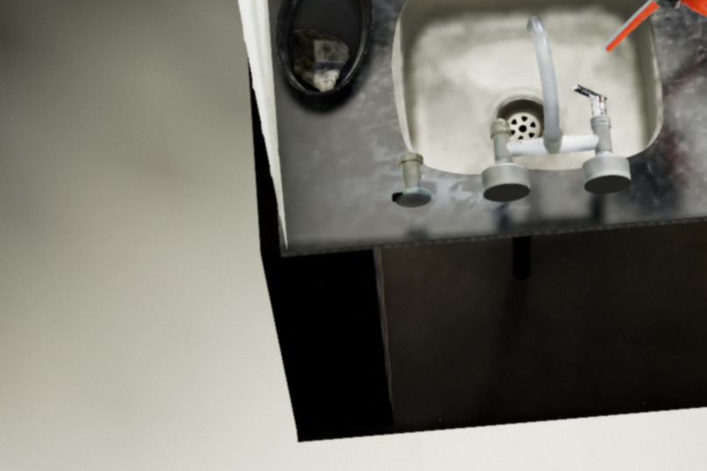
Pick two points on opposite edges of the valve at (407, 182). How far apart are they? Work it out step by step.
Actual span ≈ 8.1 cm
Opposite edges: (401, 155), (414, 207)
Span in pixels = √((414 − 401)² + (207 − 155)²) = 54 px
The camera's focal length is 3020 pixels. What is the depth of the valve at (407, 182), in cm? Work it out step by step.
Depth = focal length × actual span / span in pixels = 3020 × 8.1 / 54 = 453.0 cm
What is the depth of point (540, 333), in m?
5.554
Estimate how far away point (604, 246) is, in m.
5.619
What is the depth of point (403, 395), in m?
5.512
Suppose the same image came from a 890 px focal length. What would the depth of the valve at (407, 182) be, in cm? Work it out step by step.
Depth = focal length × actual span / span in pixels = 890 × 8.1 / 54 = 133.5 cm
